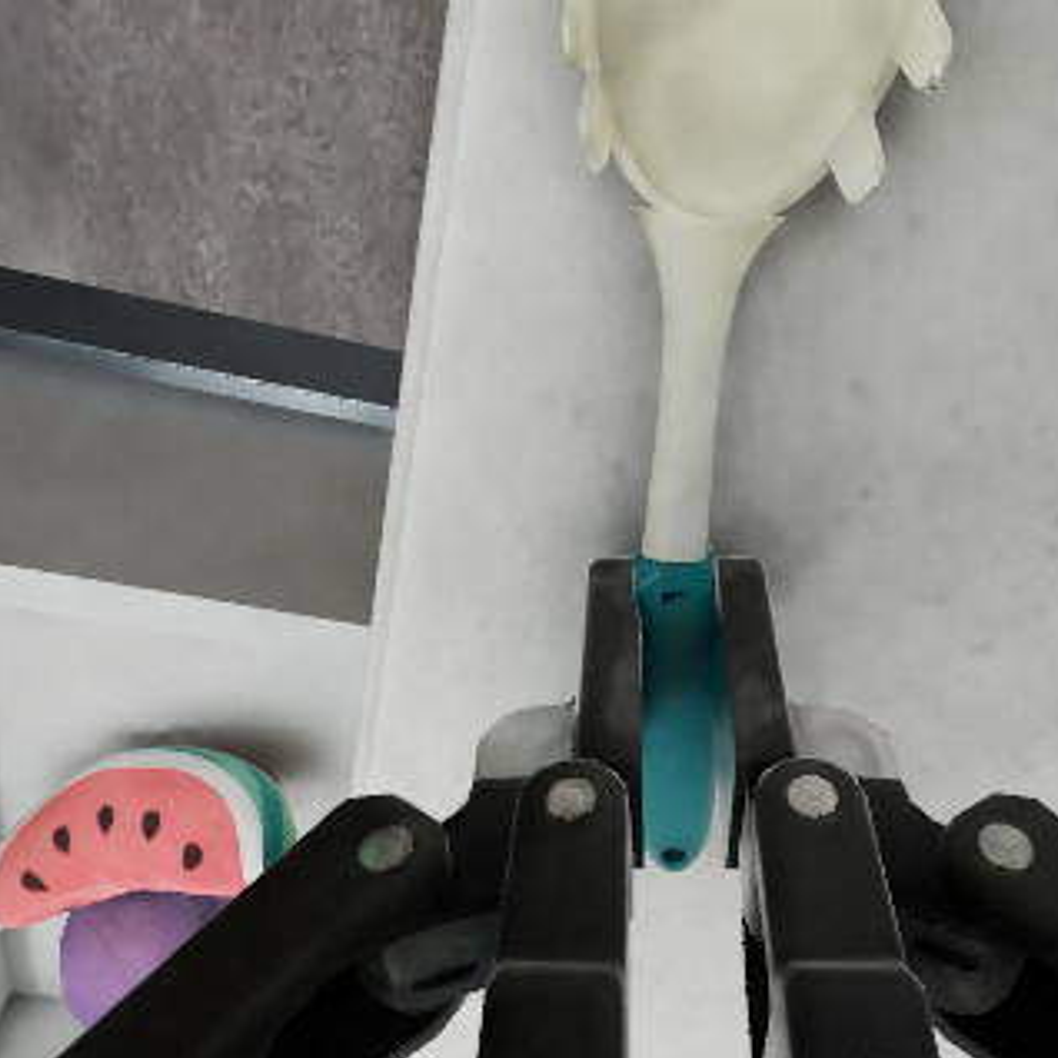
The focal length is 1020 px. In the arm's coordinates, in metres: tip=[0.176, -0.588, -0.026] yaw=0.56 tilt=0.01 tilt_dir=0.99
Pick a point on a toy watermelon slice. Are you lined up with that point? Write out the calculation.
Toy watermelon slice: at (181, 833)
Where the gripper would land: (671, 581)
Offset right in the picture: about -0.165 m
Offset up in the picture: about -0.207 m
Picture right, in the arm's axes = (cos(yaw), sin(yaw)) = (cos(0.56), sin(0.56)) = (0.847, 0.531)
Picture up, in the arm's axes = (-sin(yaw), cos(yaw)) = (-0.531, 0.847)
Move = offset right * picture right + offset up * picture up = -0.165 * (0.847, 0.531) + (-0.207) * (-0.531, 0.847) = (-0.030, -0.263) m
Target = tip + move = (0.176, -0.588) + (-0.030, -0.263) = (0.146, -0.851) m
Length of the move = sqrt((-0.030)^2 + (-0.263)^2) = 0.265 m
Lined up (within 0.02 m)? 0.265 >= 0.02, so no
